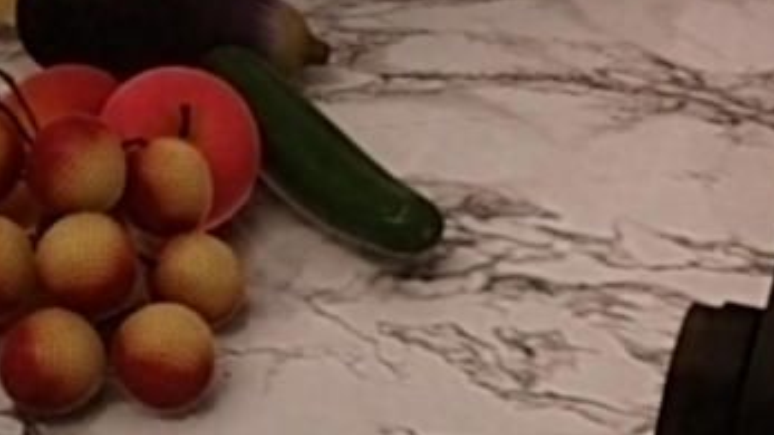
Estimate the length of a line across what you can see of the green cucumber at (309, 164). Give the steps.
Real span ≈ 3.7 cm
Edge pixels: (283, 196), (341, 127)
Apparent span = √((341 − 283)² + (196 − 127)²) = 90 px
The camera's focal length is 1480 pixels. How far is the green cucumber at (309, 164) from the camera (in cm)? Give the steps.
Distance from the camera = focal length × real span ÷ apparent span = 1480 × 3.7 ÷ 90 = 60.8 cm
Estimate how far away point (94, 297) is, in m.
0.491
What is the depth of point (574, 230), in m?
0.575
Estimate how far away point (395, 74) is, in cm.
69.7
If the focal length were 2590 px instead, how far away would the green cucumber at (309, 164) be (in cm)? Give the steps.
Distance from the camera = focal length × real span ÷ apparent span = 2590 × 3.7 ÷ 90 = 106.5 cm
